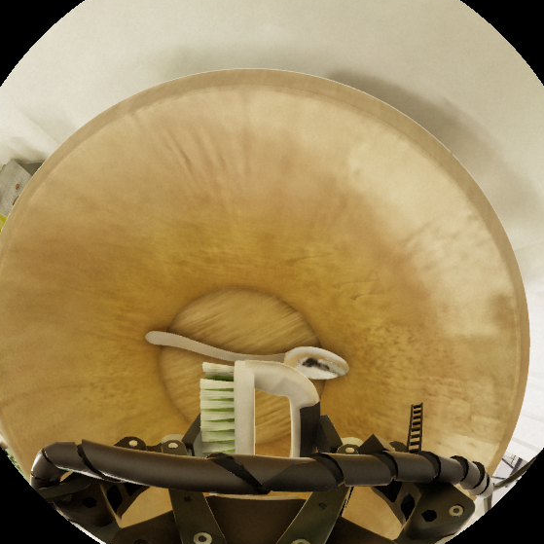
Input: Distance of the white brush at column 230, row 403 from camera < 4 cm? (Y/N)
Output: N
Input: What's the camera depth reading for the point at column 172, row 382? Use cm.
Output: 17.8 cm
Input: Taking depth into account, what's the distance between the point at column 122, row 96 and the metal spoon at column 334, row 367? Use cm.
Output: 29.2 cm
